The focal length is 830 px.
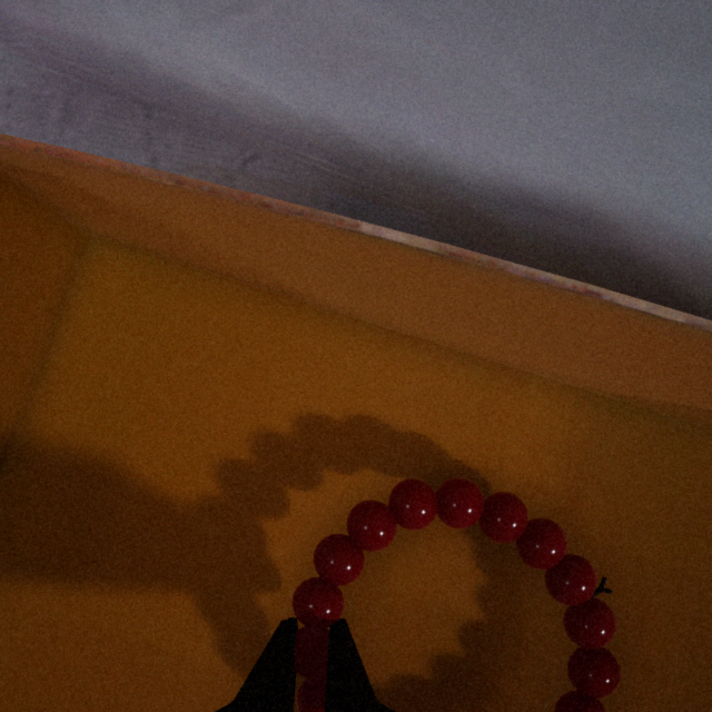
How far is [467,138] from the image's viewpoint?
18.9 centimetres

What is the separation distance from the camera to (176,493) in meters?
0.177

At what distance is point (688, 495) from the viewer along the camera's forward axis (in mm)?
173

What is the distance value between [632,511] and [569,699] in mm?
41

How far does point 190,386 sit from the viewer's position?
0.589 ft

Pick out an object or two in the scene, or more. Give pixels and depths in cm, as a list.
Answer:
- red bead bracelet (544, 552): 15.6 cm

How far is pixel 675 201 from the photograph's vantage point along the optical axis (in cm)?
18.9

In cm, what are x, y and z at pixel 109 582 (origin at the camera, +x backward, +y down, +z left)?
(-17.6, 4.8, 5.2)

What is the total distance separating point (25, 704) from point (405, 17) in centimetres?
17.7

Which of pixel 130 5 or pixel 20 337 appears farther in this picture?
pixel 130 5

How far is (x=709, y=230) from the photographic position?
188mm

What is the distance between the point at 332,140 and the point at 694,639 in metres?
0.132

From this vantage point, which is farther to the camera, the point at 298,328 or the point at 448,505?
the point at 298,328

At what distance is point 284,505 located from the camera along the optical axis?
17.6cm

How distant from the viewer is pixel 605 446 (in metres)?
0.175

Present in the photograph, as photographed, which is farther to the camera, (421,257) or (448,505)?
(448,505)

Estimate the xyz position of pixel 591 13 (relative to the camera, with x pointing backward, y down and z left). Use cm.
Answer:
(-20.2, -8.3, -5.7)
